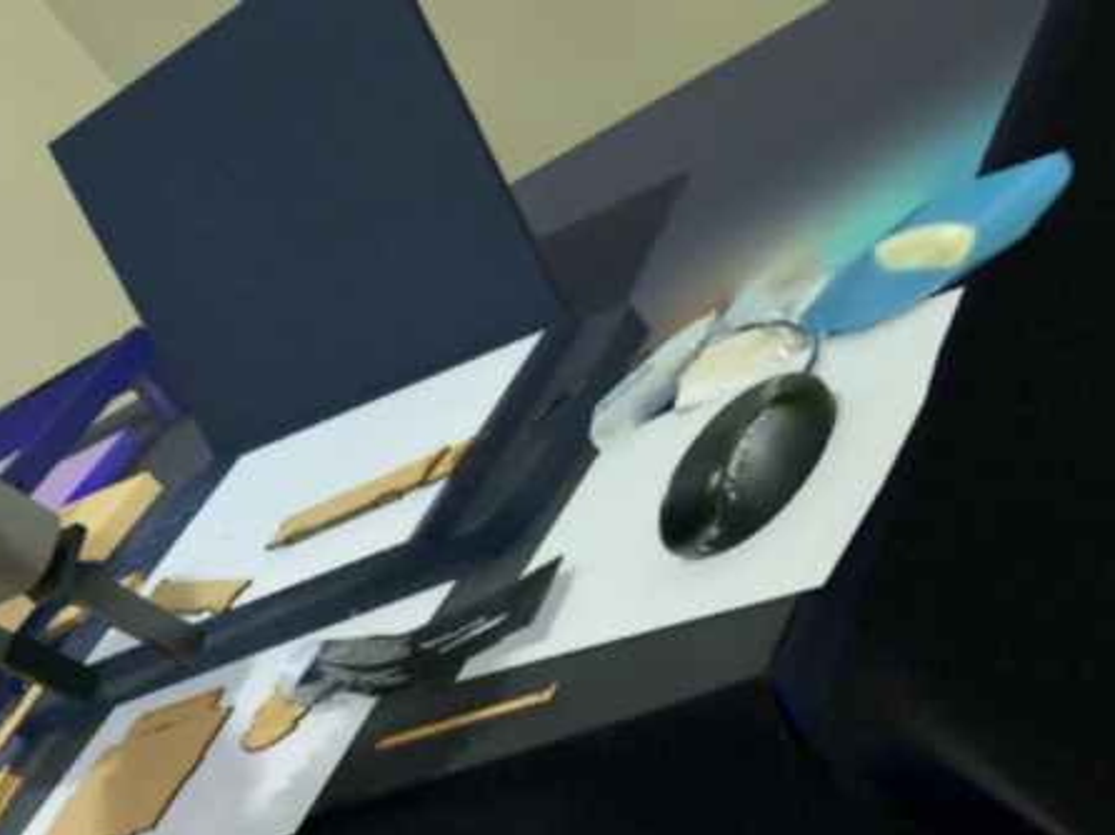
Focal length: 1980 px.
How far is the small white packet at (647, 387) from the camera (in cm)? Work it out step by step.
Physical size: about 8.8 cm
Edges: (594, 442), (719, 316)
Apparent size = sqrt((719 - 594)^2 + (442 - 316)^2) = 177 px
Distance = focal length * physical size / apparent size = 1980 * 8.8 / 177 = 98.4 cm
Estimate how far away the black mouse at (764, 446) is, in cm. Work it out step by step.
Physical size: about 9.4 cm
Edges: (665, 545), (826, 385)
Apparent size = sqrt((826 - 665)^2 + (545 - 385)^2) = 227 px
Distance = focal length * physical size / apparent size = 1980 * 9.4 / 227 = 82.0 cm
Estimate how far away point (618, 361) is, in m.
1.003
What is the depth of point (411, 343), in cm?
112.8
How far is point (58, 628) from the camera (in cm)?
123.5
